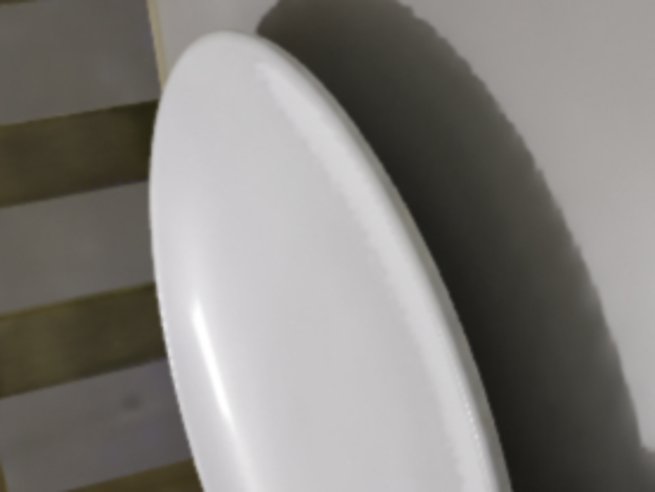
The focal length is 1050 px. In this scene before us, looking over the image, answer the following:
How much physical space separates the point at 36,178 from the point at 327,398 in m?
0.185

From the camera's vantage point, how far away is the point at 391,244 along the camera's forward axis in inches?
5.69

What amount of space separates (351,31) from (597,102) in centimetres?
5.8

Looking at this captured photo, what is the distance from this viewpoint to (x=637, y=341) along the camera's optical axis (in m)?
0.114

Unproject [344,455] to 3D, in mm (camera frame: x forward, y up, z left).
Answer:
(194, -38, -3)

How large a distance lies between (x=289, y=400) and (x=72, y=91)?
35.83 inches

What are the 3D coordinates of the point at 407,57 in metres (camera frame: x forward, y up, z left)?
(0.146, 0.026, -0.011)

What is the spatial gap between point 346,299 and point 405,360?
2.1 centimetres

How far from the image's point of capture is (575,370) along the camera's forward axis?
126 millimetres

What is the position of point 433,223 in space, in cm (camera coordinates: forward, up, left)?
(15.0, 0.3, -1.5)

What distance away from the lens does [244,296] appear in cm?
21.9

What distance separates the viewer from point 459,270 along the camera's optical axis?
0.146 meters

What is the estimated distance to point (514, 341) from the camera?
137 millimetres

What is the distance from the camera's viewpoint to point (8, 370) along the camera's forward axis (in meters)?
0.353

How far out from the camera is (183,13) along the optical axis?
229mm

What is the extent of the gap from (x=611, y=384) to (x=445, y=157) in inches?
1.58

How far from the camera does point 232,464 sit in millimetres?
239
